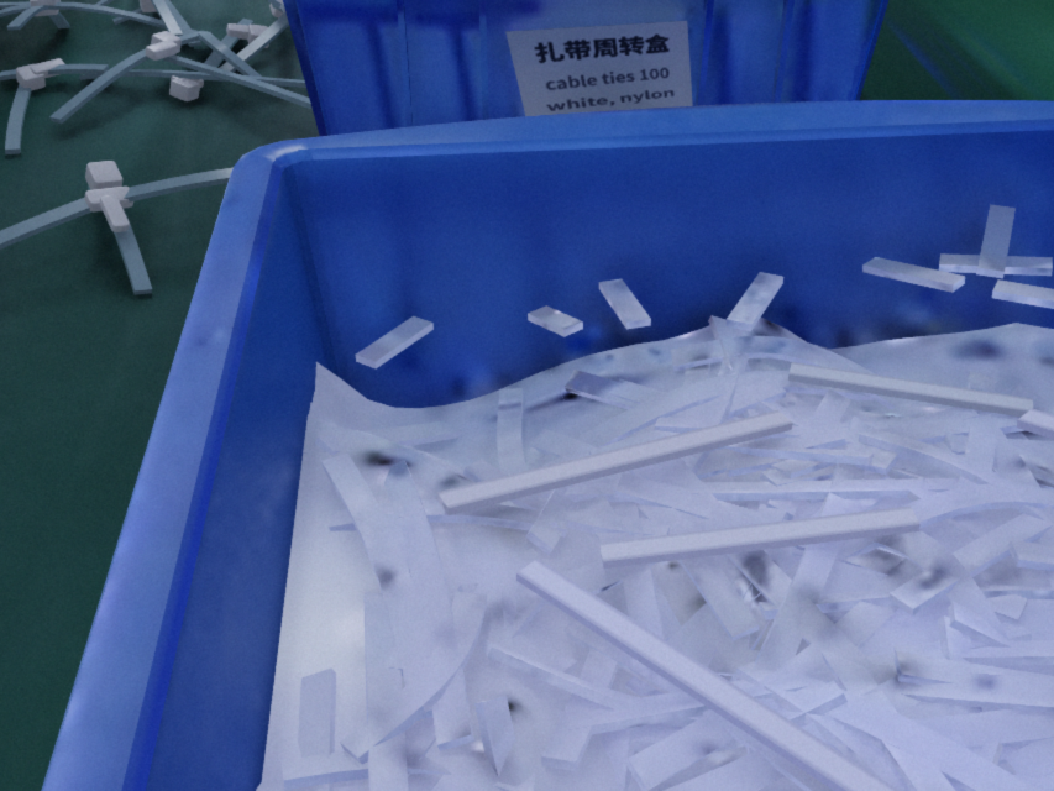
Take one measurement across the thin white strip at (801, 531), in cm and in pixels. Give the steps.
Actual span ≈ 4.5 cm
Opposite edges: (600, 555), (916, 518)
Span in the image = √((916 − 600)² + (555 − 518)²) = 318 px
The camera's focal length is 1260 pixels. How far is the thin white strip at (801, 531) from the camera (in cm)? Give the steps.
Distance from the camera = focal length × actual span / span in the image = 1260 × 4.5 / 318 = 17.8 cm
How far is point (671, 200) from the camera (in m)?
0.229
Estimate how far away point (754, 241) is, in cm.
23.3
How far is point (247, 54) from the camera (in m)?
0.502
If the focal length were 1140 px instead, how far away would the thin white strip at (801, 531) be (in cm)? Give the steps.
Distance from the camera = focal length × actual span / span in the image = 1140 × 4.5 / 318 = 16.1 cm
